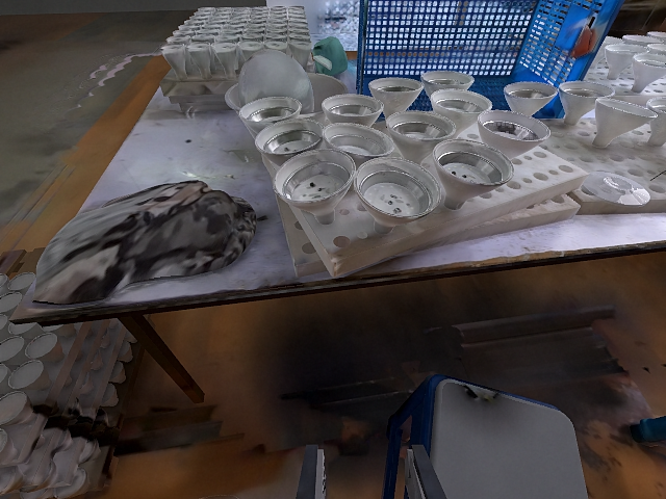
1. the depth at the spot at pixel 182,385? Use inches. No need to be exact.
39in
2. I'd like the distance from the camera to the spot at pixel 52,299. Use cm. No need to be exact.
47cm
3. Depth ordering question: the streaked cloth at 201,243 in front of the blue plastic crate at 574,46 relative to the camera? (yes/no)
yes
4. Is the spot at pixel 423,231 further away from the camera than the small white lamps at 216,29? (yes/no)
no
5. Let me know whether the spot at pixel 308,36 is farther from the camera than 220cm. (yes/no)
no
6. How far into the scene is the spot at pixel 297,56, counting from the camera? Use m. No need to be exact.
0.85m
